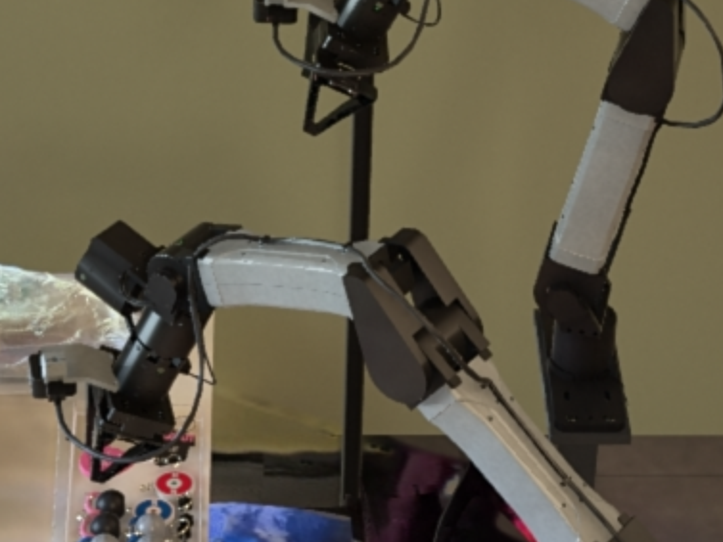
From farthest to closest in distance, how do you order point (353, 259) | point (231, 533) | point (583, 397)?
point (231, 533) → point (583, 397) → point (353, 259)

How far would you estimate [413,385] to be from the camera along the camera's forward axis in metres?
2.536

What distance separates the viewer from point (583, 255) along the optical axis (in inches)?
113.24

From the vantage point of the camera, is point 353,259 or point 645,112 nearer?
point 353,259

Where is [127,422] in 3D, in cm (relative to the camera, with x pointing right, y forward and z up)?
(-21.5, 274.3, -13.9)

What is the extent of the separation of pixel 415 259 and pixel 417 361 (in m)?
0.093

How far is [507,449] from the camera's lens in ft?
8.326

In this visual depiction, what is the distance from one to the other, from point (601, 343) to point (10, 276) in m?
0.627

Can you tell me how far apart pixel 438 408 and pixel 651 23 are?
1.393 ft

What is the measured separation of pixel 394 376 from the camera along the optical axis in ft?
8.348

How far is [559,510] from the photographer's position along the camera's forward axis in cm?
253.5

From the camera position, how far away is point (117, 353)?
2814mm

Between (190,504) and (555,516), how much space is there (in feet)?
1.397

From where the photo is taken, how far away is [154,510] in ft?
9.225

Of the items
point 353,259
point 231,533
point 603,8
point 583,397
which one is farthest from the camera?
point 231,533

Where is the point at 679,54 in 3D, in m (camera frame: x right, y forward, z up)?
(0.298, 2.772, 0.203)

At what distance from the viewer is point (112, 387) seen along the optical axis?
274.9 centimetres

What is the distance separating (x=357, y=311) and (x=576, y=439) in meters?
0.457

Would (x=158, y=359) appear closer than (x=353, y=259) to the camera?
No

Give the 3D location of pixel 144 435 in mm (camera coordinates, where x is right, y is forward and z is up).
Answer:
(-200, 2756, -152)

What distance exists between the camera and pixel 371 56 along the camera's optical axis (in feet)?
9.085

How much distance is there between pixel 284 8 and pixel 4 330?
19.41 inches
